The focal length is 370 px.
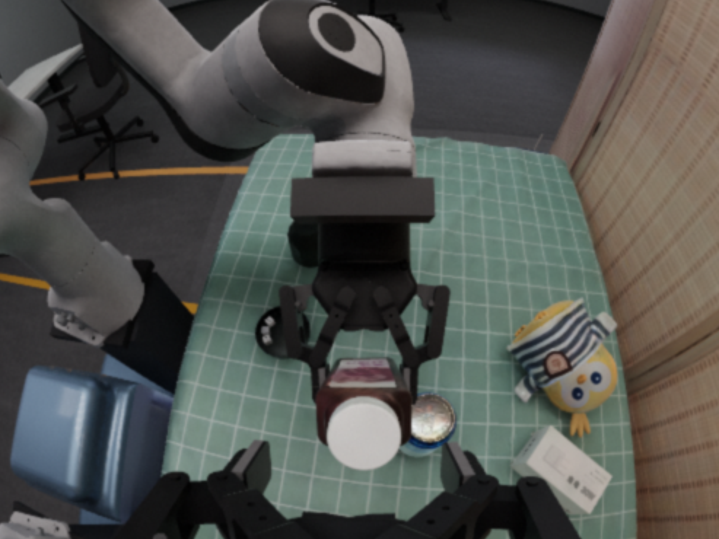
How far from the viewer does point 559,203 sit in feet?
2.233

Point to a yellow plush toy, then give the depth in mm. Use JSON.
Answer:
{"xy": [584, 372], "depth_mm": 398}

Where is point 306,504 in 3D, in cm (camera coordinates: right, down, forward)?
(-7.0, 30.2, 40.5)

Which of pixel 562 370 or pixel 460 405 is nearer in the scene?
pixel 562 370

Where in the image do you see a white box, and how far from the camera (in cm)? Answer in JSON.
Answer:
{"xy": [562, 472], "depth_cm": 36.0}

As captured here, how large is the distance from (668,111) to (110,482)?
1.145 m

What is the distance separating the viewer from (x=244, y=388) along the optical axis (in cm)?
49.3

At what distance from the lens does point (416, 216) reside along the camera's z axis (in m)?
0.226

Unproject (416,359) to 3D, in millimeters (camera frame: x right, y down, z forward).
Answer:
(45, 70, 282)

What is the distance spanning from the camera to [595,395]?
39.6 centimetres

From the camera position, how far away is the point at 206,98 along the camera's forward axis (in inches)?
9.59

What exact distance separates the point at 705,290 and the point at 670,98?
330 mm

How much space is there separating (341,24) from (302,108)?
0.067m

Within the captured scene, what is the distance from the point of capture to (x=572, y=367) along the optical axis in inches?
15.79

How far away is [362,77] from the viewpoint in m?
0.228

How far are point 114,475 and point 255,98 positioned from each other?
24.38 inches

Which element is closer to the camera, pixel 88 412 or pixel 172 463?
pixel 172 463

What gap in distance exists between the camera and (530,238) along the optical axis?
633 millimetres

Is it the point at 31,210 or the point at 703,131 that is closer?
the point at 31,210
